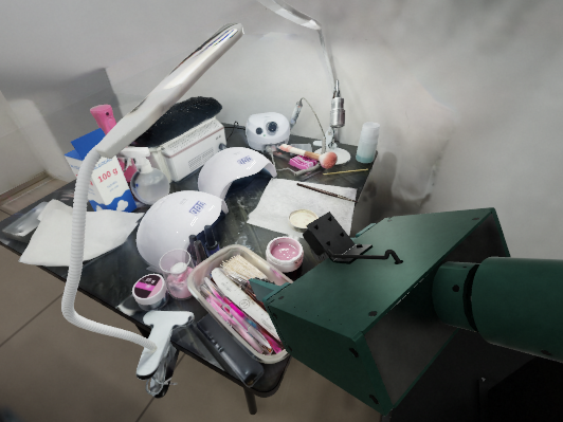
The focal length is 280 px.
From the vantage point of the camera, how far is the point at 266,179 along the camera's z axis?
0.743 m

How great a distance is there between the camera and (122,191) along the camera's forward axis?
0.594 meters

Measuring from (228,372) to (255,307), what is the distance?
0.309 ft

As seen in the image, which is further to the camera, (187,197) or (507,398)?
(507,398)

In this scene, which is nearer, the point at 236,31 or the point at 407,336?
the point at 407,336

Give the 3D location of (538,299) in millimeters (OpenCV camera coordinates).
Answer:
(102, 36, 122)

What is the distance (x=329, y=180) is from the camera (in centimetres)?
73.9

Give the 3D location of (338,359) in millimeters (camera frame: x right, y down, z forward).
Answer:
(28, 78, 147)

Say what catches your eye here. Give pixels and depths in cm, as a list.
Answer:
- white paper towel sheet (276, 214): 62.9 cm
- white uv lamp (174, 216): 49.3 cm
- white dust collector (203, 136): 75.5 cm
- white nail drill machine (270, 123): 81.7 cm

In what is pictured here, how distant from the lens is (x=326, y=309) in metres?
0.161

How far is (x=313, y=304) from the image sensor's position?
172 mm

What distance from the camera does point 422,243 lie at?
0.194 metres

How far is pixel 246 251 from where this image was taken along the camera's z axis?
1.588 ft

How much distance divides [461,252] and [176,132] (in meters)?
0.667

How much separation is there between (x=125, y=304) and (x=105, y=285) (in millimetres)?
65

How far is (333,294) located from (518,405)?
65.7 centimetres

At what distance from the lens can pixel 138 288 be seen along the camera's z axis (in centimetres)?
43.2

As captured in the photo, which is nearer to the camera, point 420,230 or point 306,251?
point 420,230
